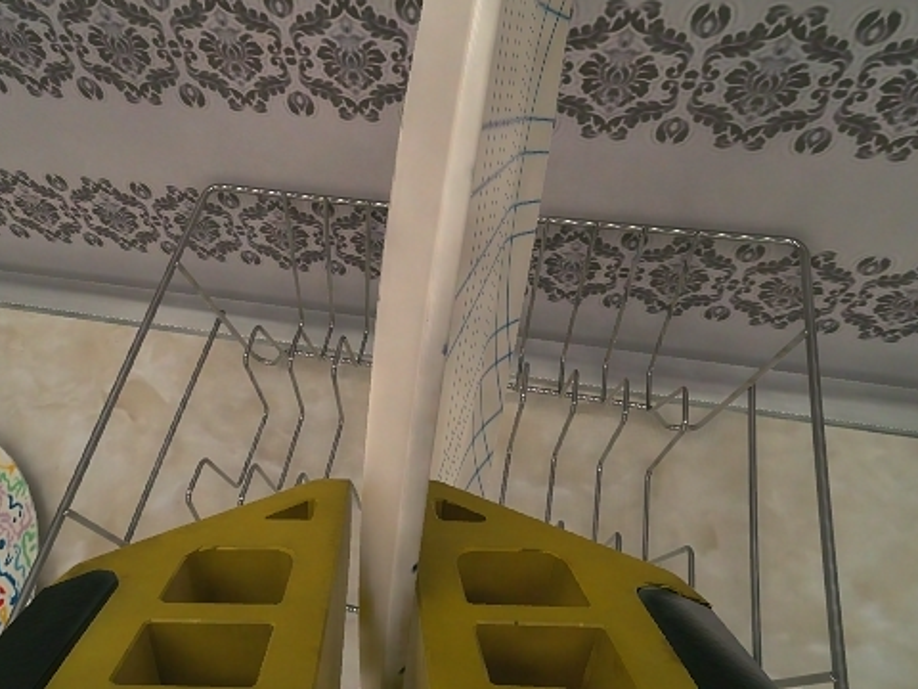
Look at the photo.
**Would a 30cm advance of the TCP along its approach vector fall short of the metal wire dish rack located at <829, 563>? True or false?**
false

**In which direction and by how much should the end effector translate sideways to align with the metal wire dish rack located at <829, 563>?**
right: 0.171m

